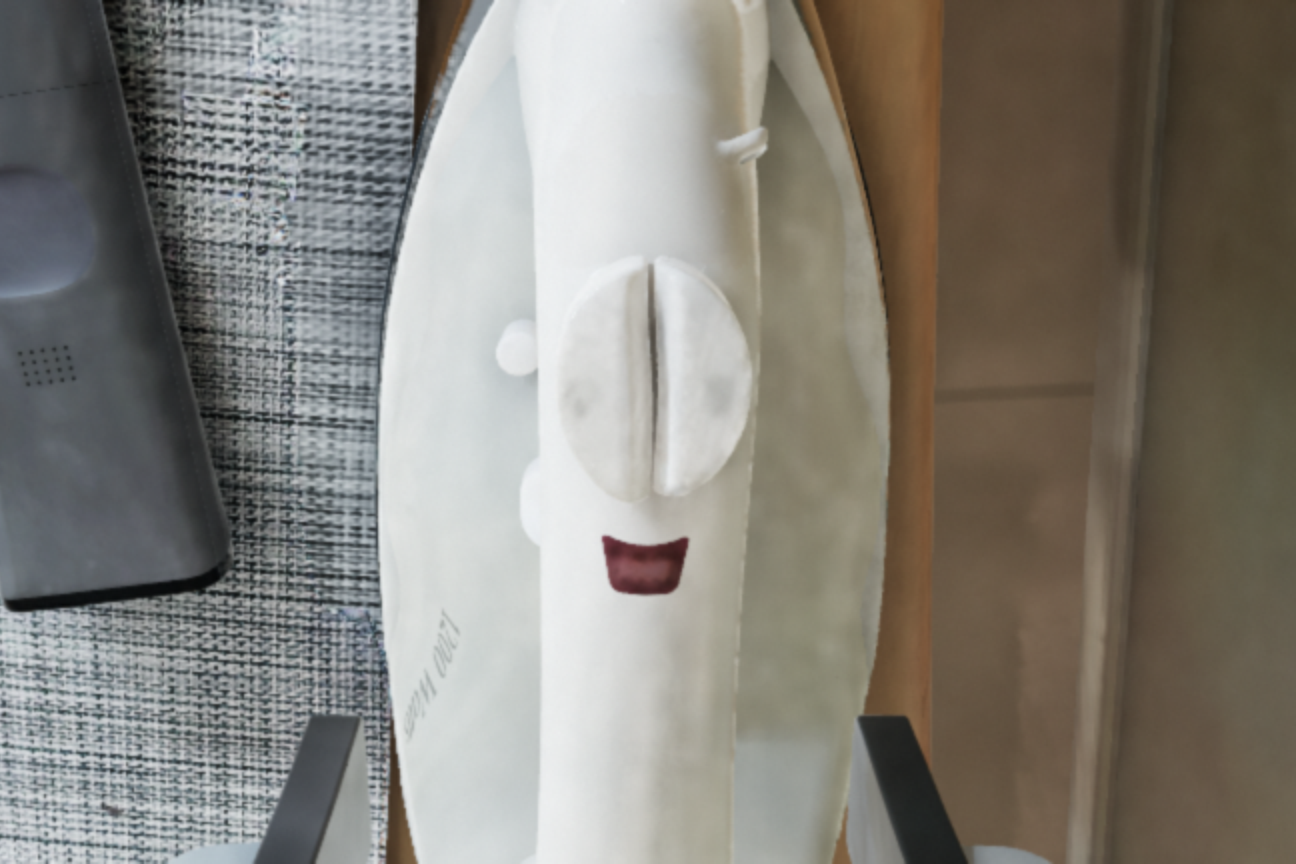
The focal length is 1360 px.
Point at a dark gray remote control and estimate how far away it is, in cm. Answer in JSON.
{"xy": [39, 249], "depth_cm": 28.3}
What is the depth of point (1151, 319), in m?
0.878
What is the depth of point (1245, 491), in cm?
75.7
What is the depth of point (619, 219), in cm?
19.6
